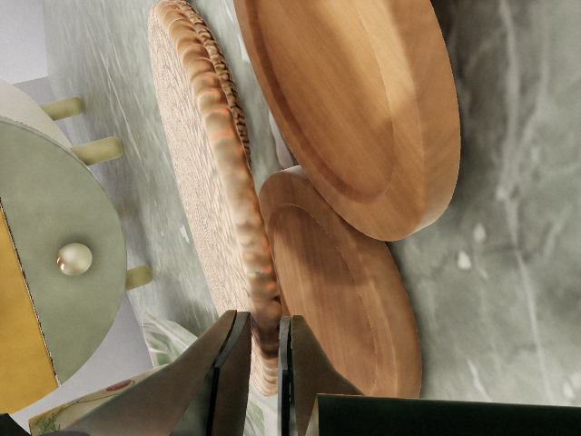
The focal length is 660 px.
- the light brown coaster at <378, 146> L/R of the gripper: right
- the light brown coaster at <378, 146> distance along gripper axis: 2.9 centimeters
